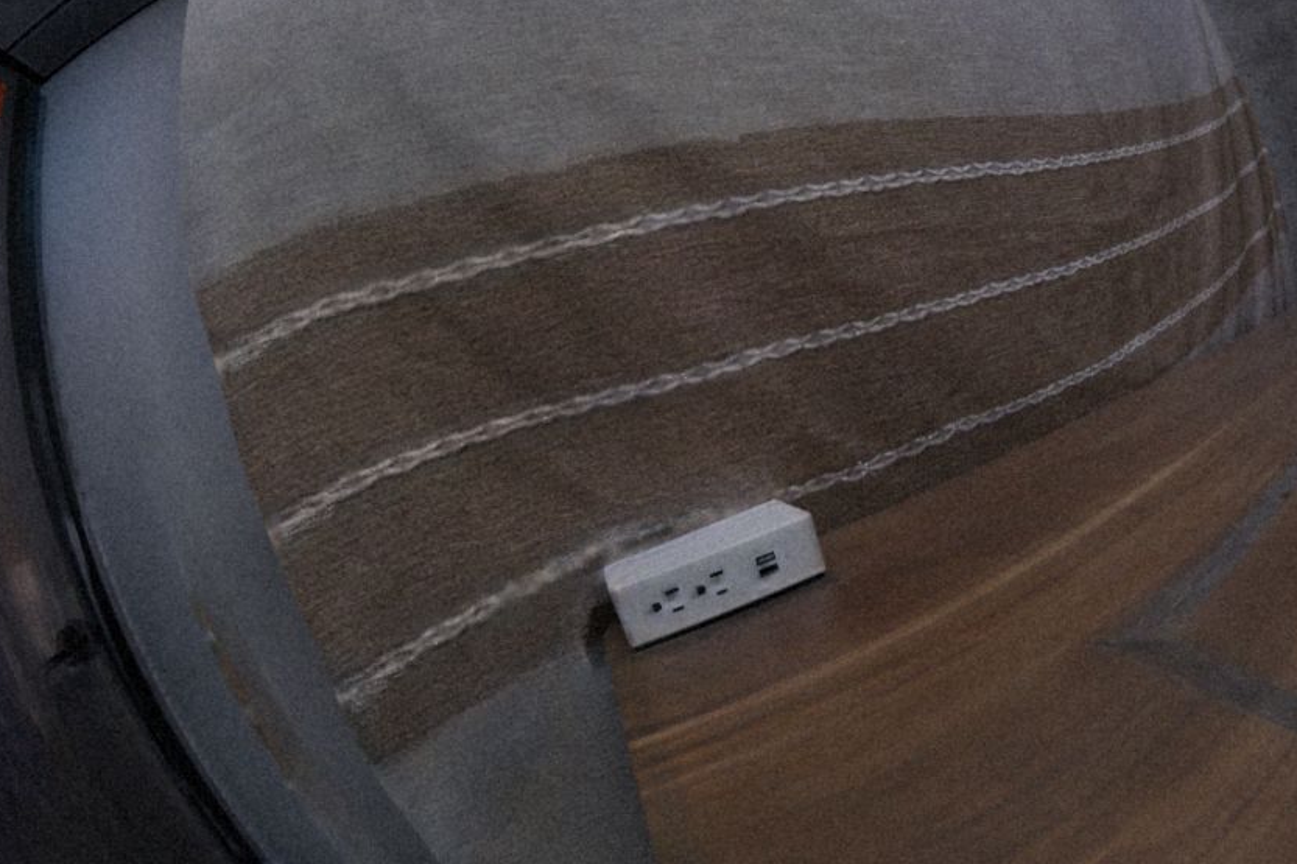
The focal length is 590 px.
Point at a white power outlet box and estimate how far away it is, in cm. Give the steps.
Location: (737, 581)
Edges: (616, 611), (815, 532)
Size in pixels = √((815 − 616)² + (611 − 532)²) = 214 px
Physical size ≈ 13.8 cm
Depth = focal length × physical size / size in pixels = 590 × 13.8 / 214 = 38.0 cm
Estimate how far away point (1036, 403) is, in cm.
50.4
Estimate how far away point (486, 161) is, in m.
0.33
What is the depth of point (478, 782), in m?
0.35
